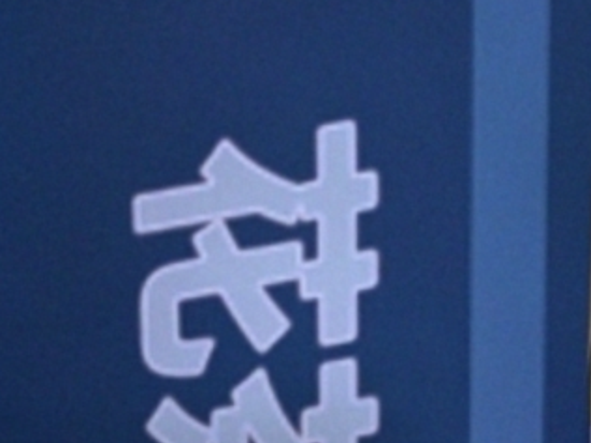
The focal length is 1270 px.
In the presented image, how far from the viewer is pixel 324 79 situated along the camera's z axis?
102 mm

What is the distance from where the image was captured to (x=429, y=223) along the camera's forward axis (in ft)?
0.34

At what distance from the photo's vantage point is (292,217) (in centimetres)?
10.3

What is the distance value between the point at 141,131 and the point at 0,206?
1.3cm

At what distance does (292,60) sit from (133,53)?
0.042 ft

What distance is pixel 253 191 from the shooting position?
103mm

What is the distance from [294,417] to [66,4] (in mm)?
38

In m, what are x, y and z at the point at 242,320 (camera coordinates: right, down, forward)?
(-0.004, 0.008, 0.104)

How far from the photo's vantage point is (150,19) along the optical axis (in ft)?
0.34

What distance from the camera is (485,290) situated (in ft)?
0.34

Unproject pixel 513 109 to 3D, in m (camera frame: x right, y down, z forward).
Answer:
(0.017, -0.009, 0.101)

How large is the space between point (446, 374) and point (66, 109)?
0.04 metres

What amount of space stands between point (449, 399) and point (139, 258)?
1.10 inches

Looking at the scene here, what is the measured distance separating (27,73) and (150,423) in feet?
0.10

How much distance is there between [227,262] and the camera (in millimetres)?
104

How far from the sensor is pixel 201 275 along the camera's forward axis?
0.10 m

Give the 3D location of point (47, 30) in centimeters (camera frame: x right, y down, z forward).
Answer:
(-2.0, -1.5, 10.3)

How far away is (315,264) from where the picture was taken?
0.339 ft
